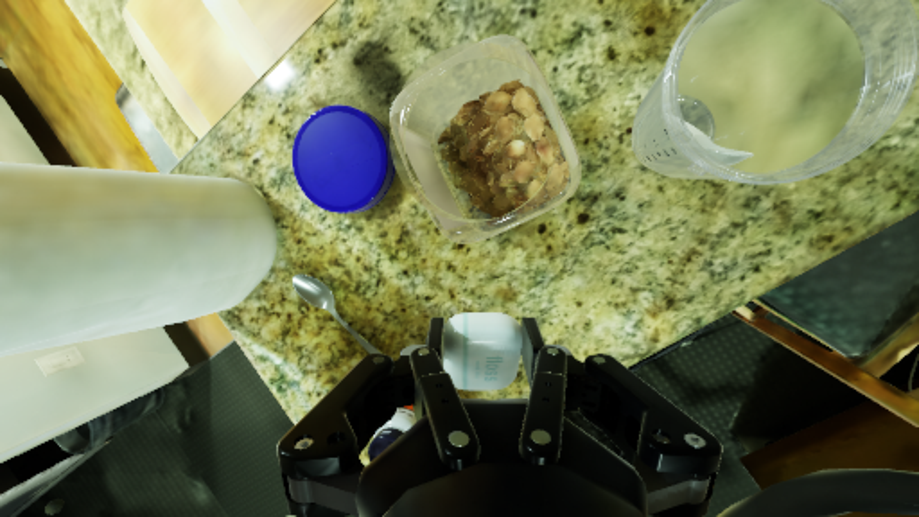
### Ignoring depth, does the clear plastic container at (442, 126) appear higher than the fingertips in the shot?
Yes.

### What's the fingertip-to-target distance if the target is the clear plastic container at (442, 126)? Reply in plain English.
Looks like 25.9cm.

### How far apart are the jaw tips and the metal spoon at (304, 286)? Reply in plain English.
About 31.5cm.

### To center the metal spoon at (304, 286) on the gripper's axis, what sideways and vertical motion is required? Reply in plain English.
Move the gripper 19.7cm left and 7.1cm down.

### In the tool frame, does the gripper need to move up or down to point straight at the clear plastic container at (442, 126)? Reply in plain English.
You'd move up.

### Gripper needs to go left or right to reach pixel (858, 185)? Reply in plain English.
Should be right.

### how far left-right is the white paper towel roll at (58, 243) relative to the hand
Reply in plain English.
Roughly 28.0cm left.

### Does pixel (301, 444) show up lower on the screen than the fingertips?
Yes.

